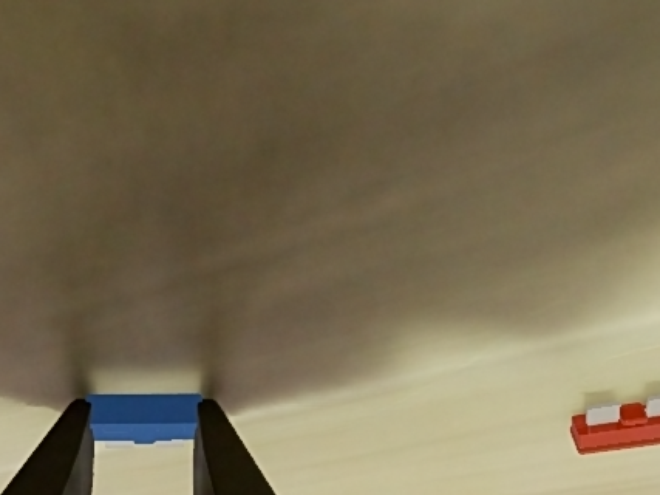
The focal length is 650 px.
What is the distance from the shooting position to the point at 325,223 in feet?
0.221

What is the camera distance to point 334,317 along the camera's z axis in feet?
0.283

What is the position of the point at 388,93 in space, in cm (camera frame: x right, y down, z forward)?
(0.4, -1.2, 5.2)

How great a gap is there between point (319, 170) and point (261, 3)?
0.020m

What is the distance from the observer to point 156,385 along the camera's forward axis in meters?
0.100

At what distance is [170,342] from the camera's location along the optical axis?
87mm

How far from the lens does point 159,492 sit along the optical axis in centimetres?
15.4

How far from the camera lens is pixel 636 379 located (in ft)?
0.387

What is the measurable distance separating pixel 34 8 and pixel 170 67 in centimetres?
1.1

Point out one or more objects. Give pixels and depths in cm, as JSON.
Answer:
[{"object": "blue fuse", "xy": [124, 429], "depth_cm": 10.2}, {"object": "red fuse", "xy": [595, 436], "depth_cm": 12.8}]

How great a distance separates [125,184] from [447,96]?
0.095 feet

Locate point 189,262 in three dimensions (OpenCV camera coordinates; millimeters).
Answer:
(-16, 1, 70)

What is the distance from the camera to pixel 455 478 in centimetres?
16.4

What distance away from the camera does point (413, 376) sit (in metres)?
0.107
